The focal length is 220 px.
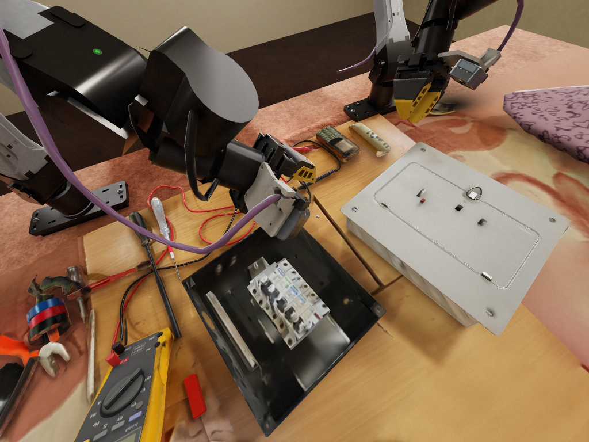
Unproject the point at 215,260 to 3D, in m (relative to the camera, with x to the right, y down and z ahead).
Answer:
(-0.135, 0.068, 0.382)

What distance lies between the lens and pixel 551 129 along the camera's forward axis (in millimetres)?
461

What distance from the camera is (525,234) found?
1.126 ft

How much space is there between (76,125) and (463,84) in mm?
534

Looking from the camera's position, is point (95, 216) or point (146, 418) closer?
point (146, 418)

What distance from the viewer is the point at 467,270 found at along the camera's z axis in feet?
1.05

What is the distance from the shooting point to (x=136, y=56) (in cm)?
19.5

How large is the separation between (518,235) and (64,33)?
570 mm

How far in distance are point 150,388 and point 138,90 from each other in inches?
12.89

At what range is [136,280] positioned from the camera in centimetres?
41.2

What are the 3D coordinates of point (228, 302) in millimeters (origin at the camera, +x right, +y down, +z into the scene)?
(-115, 142, 392)

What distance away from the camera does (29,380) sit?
1.098 feet

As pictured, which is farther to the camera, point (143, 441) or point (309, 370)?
point (309, 370)

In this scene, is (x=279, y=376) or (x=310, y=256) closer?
(x=279, y=376)

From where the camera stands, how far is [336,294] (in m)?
0.39

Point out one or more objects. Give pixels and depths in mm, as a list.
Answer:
- grey box cover (440, 242): 344 mm
- pliers (11, 346): 355 mm
- beige remote control (372, 142): 550 mm
- yellow multimeter (138, 370): 285 mm

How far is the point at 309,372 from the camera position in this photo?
332 millimetres

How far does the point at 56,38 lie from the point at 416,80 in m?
0.46
